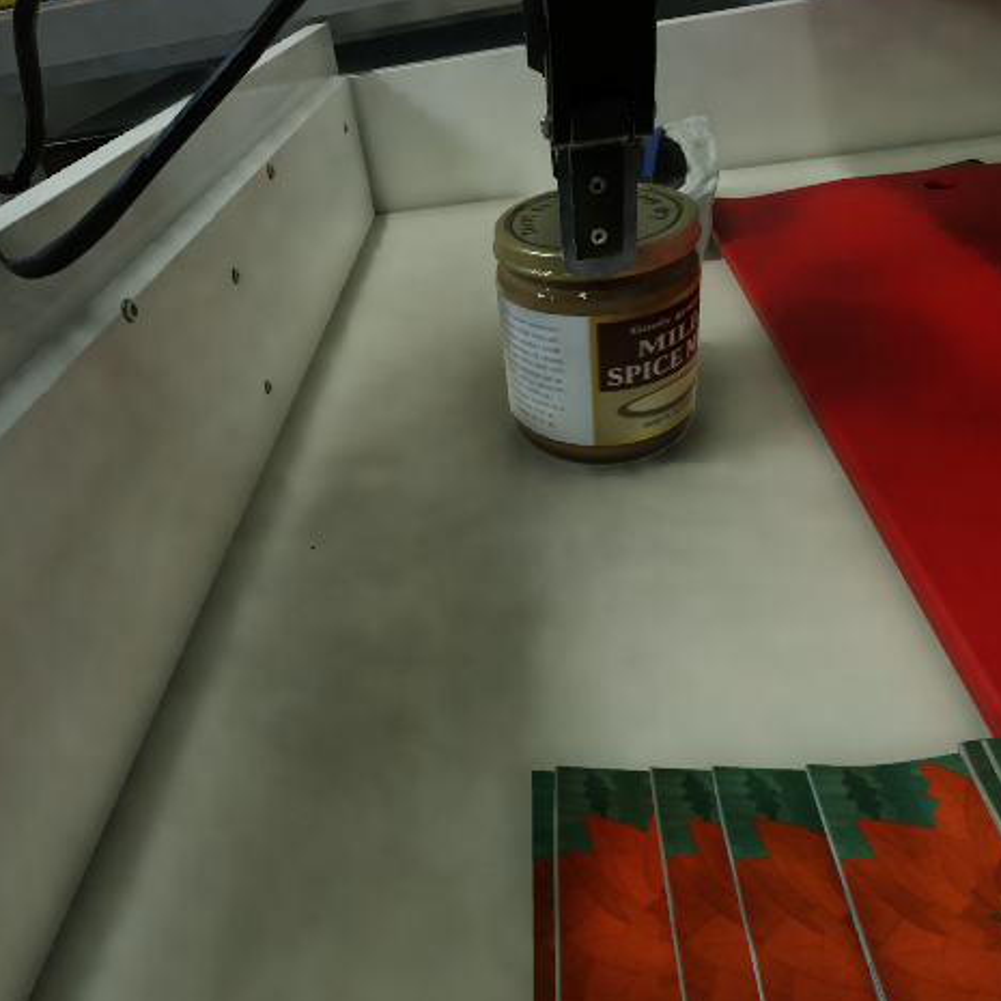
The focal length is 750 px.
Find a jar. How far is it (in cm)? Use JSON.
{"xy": [612, 410], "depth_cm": 27.0}
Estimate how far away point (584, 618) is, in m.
0.232
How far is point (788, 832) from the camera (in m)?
0.169
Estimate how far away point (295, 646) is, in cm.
24.3
